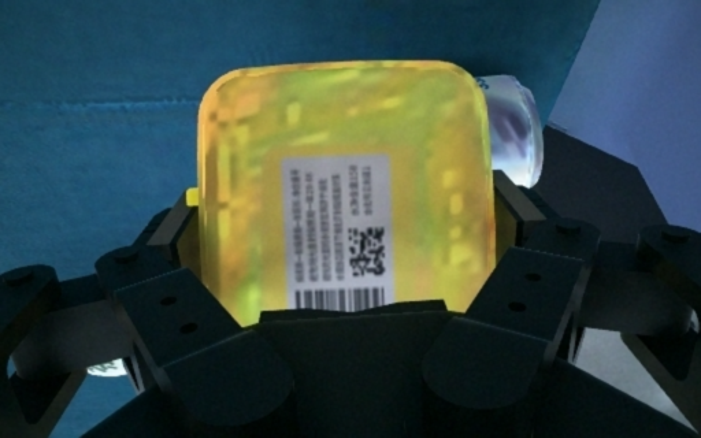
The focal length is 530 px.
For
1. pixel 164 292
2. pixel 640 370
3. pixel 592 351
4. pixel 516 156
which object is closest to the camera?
pixel 164 292

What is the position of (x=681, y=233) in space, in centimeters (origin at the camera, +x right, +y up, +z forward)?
(6.2, -0.3, 9.9)

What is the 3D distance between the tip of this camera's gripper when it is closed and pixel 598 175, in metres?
0.55

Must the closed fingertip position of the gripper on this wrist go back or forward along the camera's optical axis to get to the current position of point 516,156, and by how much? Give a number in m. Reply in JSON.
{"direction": "forward", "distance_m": 0.091}

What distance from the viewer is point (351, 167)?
0.12m

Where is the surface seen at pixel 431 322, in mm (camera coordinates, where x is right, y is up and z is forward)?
(13, -16, 82)

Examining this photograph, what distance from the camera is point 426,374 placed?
0.06m

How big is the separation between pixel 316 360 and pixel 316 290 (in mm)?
48

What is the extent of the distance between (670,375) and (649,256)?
0.02 meters

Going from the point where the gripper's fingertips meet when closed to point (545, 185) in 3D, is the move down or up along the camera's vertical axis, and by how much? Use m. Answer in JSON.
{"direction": "up", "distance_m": 0.035}

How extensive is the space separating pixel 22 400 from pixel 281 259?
0.186ft

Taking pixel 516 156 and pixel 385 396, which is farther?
pixel 516 156

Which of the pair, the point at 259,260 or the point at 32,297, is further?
the point at 259,260

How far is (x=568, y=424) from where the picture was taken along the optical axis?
62 millimetres

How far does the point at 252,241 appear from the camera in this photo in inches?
4.85

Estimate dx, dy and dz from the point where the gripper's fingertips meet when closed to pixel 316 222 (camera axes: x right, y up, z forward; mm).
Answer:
(-6, -4, -30)

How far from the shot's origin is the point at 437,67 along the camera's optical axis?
4.78 inches

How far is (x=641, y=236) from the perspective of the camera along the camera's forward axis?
0.336 ft

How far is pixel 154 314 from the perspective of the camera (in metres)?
0.08

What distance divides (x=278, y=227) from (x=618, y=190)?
0.58m

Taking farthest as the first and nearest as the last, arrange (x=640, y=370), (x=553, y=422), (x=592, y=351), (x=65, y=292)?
(x=592, y=351)
(x=640, y=370)
(x=65, y=292)
(x=553, y=422)

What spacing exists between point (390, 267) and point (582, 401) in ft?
0.20

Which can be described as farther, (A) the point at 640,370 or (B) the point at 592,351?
(B) the point at 592,351

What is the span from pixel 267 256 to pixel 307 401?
5.9 cm

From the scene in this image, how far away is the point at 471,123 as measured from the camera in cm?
12.1

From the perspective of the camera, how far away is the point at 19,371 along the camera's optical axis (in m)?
0.10

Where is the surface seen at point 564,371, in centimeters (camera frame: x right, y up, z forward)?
(2.9, -2.0, 7.1)
